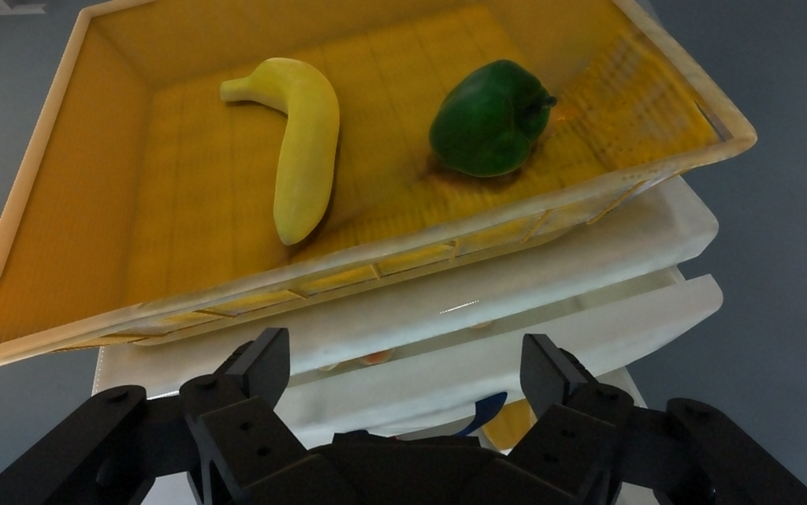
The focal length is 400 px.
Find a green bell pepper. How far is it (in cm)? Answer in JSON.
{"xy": [484, 117], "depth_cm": 21.4}
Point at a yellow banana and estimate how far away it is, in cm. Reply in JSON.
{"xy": [298, 215], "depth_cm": 24.0}
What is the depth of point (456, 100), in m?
0.23
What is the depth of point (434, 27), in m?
0.37
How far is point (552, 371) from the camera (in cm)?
11.5
